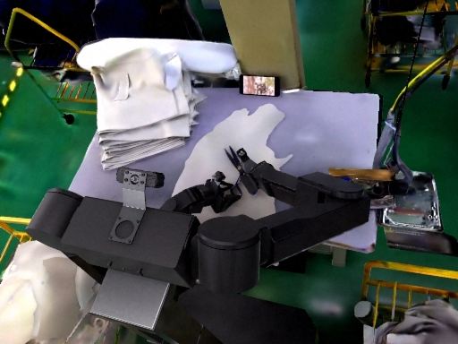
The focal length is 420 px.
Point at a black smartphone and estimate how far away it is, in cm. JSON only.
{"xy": [249, 85], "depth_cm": 166.9}
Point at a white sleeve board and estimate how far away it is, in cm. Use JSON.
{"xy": [131, 49], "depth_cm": 170.6}
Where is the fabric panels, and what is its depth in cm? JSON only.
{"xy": [179, 124], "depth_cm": 162.4}
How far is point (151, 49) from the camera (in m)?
1.680
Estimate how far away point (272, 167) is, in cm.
124.2
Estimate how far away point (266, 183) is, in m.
1.204
